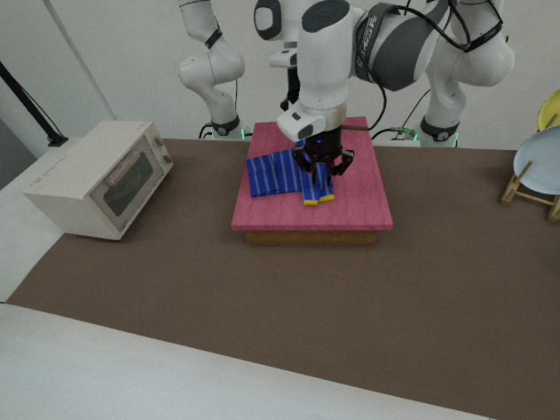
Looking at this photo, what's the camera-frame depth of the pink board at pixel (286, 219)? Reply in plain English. It's roughly 67 cm from the lens.
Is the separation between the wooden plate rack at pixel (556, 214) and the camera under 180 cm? yes
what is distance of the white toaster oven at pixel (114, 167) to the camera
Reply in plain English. Depth: 75 cm.
